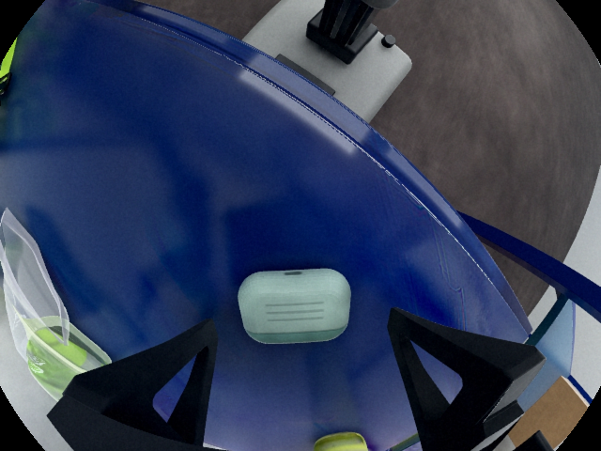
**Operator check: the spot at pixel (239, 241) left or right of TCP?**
left

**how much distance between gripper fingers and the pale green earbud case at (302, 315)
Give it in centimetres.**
about 0.7 cm

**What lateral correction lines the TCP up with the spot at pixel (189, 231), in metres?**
left: 0.061 m

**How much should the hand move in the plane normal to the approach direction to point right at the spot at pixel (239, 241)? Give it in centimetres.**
left: 3.2 cm, then up: 3.6 cm

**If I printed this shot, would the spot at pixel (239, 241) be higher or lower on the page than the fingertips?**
higher

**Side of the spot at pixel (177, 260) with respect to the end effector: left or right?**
left

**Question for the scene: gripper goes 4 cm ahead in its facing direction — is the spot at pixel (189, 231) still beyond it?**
no

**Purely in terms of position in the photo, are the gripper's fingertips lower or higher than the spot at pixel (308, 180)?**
lower

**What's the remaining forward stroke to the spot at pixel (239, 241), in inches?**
about 1.0 in

